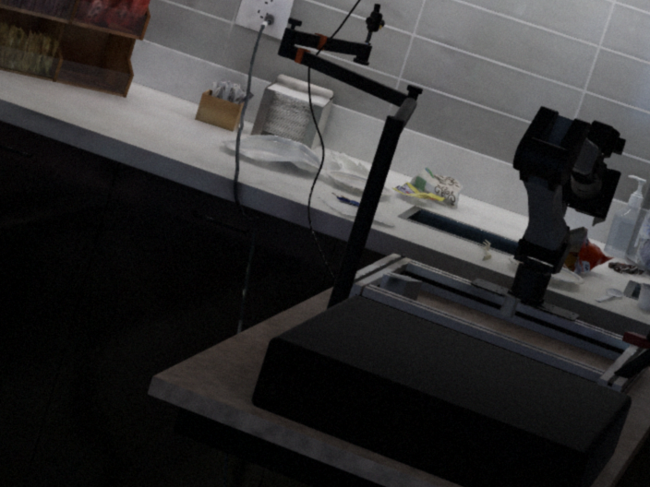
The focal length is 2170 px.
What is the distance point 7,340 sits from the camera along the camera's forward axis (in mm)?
4354

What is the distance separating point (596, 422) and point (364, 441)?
337mm

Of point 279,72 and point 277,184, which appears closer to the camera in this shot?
point 277,184

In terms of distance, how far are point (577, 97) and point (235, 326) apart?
1.024 meters

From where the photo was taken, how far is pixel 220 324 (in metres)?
4.252

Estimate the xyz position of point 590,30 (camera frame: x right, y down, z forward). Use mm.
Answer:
(580, -465, 4752)

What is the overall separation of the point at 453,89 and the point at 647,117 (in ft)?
1.418

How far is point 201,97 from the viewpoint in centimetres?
471.2

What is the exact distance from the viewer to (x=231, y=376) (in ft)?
9.907

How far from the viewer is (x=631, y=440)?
3.355m

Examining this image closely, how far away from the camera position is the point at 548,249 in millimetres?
3909

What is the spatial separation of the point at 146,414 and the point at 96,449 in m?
0.130

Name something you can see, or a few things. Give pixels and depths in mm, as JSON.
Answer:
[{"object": "small white plate", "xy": [343, 181], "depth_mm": 4434}, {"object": "large white plate", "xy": [284, 153], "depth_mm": 4581}, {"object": "yellow-green packets", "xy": [2, 29], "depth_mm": 4595}]

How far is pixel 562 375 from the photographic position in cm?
318.4

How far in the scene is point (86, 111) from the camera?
4425mm

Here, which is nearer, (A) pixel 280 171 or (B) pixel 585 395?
(B) pixel 585 395

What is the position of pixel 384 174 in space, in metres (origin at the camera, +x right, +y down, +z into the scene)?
(0.093, -0.107, 3.385)
